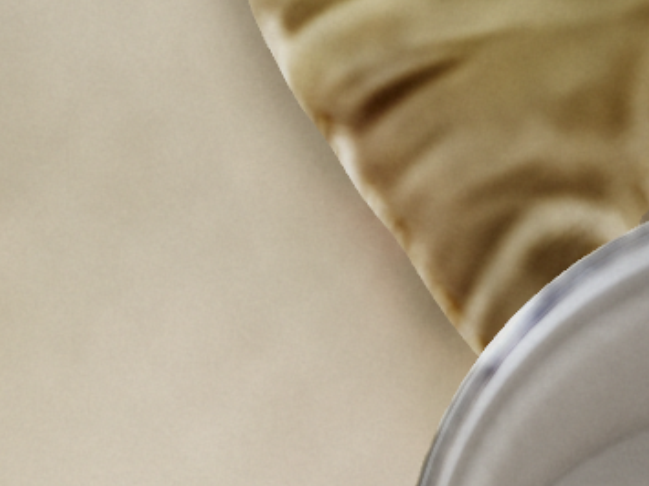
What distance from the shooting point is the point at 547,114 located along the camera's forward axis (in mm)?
660

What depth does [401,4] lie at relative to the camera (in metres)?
0.667

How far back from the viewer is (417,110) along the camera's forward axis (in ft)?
2.165

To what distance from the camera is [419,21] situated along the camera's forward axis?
666 millimetres

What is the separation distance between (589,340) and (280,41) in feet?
0.556

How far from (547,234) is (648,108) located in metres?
0.027

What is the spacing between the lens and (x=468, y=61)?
0.662 metres

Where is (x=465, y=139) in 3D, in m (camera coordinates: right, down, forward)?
(0.021, -0.016, 0.657)

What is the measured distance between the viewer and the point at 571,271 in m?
0.500

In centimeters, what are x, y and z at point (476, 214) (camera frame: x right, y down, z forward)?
(2.3, -0.4, 65.5)

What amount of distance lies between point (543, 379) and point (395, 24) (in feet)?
0.519

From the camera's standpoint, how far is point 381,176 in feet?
2.173

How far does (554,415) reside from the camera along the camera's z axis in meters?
0.543

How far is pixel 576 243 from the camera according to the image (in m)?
0.659

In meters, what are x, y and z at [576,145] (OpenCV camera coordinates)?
(0.038, -0.015, 0.660)
